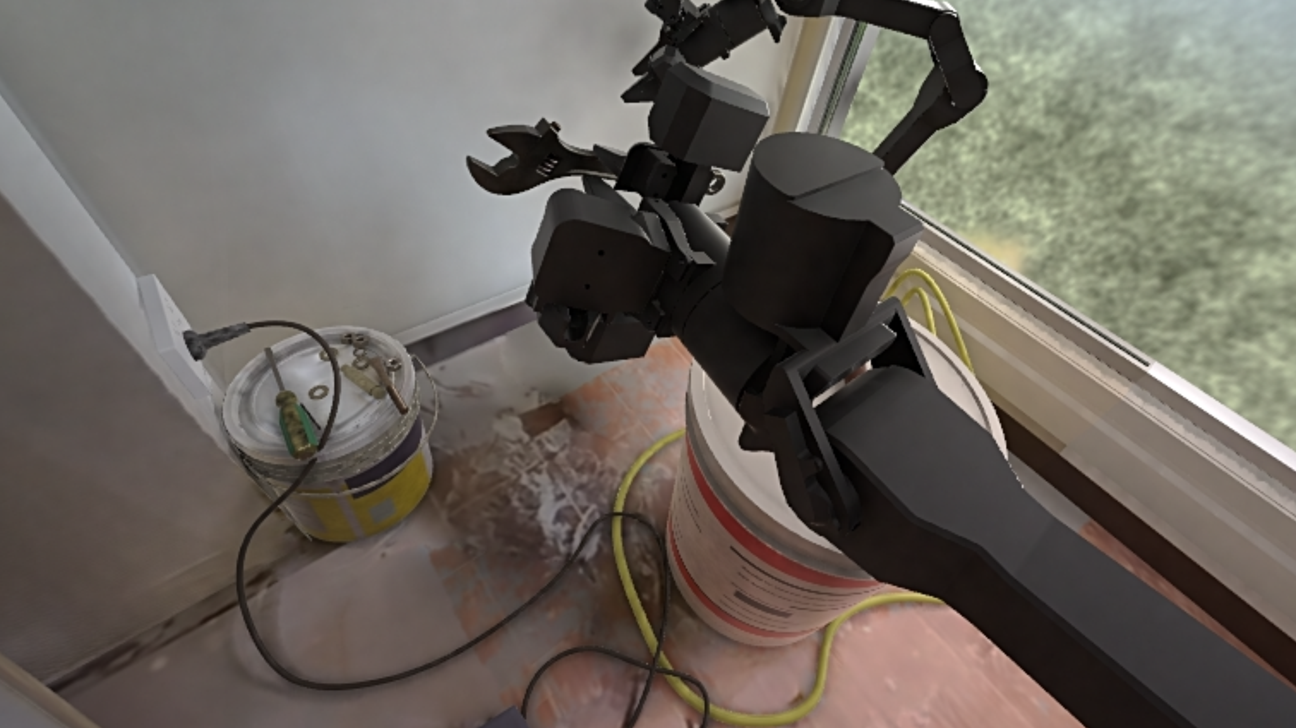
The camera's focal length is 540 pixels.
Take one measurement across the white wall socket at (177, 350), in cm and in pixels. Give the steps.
Actual size ≈ 12.9 cm
Edge pixels: (152, 274), (193, 398)
Size in pixels = √((193 - 152)² + (398 - 274)²) = 131 px
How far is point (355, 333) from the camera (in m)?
0.665
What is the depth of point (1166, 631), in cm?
16.8
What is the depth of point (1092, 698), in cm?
16.8
